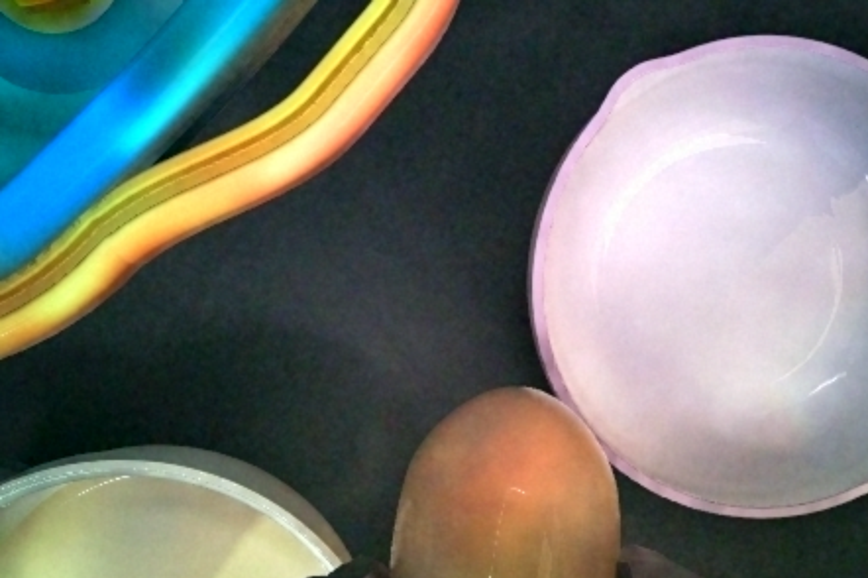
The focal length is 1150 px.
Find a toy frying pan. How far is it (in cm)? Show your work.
Location: (800, 364)
Opposite edges: (765, 35), (765, 517)
Size in pixels = 517 - 35 = 482 px
True size ≈ 11.7 cm
Depth = focal length × true size / size in pixels = 1150 × 11.7 / 482 = 27.9 cm
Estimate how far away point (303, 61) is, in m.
0.29
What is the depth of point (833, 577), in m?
0.32
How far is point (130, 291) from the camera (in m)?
0.29
